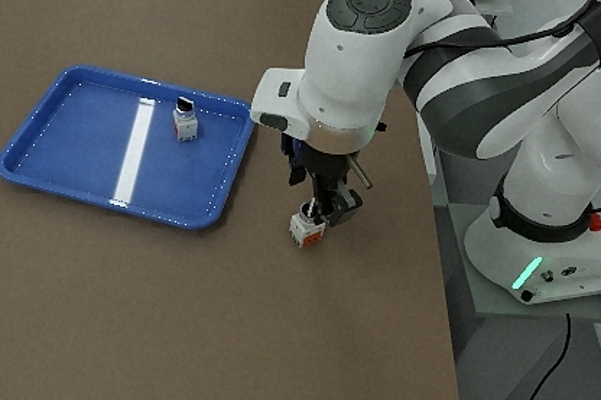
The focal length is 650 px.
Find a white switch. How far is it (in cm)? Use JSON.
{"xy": [187, 122], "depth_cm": 98.3}
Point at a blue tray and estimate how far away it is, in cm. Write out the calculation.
Position in the image: (122, 155)
Edge pixels: (28, 115), (236, 170)
Span in pixels = sqrt((236 - 28)^2 + (170 - 115)^2) = 215 px
Physical span ≈ 33.1 cm
Distance from the camera = focal length * physical span / span in pixels = 650 * 33.1 / 215 = 100.1 cm
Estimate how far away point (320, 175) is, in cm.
75.0
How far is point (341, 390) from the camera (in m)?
0.746
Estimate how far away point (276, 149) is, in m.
1.011
